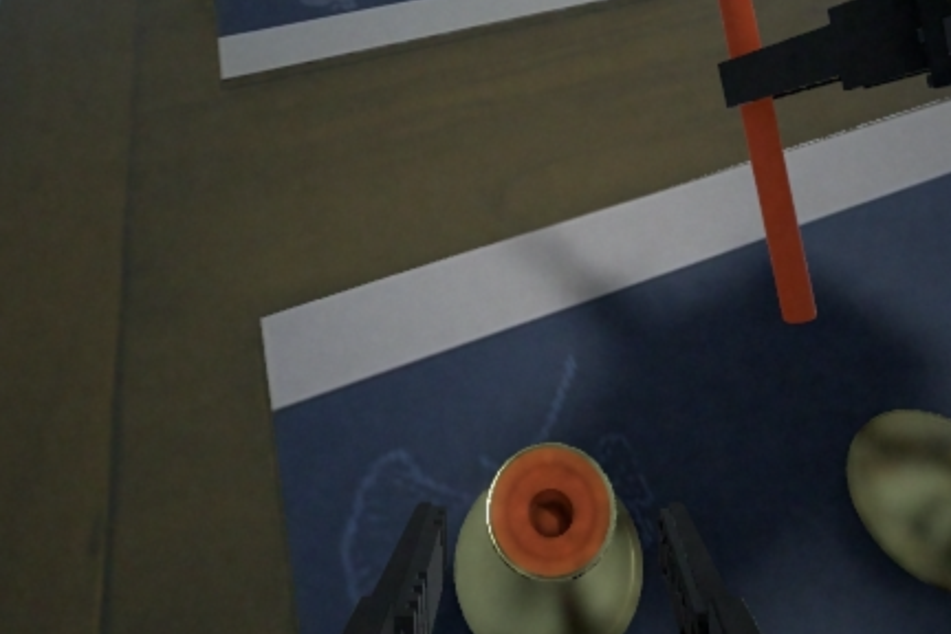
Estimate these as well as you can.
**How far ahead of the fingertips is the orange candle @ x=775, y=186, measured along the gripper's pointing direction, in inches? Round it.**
roughly 3 in

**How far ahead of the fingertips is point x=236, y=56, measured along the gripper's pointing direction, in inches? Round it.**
roughly 11 in

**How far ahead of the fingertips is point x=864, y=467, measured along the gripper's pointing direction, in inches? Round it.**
roughly 3 in

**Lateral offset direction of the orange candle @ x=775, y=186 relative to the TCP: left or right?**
right

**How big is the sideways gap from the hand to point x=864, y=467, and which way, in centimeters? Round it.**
right by 12 cm

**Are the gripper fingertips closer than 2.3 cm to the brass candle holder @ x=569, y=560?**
yes

